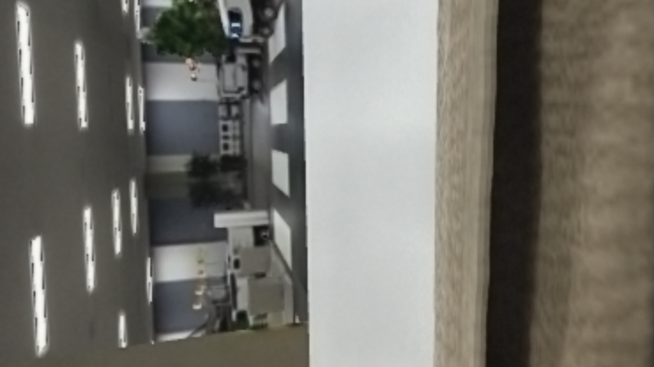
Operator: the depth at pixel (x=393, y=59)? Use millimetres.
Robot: 256
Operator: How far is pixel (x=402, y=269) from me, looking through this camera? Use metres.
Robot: 0.257
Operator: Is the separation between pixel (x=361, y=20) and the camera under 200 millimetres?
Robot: No.
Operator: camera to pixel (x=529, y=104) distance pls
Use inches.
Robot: 5.0
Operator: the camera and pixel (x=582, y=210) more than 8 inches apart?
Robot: No.
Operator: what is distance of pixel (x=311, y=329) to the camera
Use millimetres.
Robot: 511
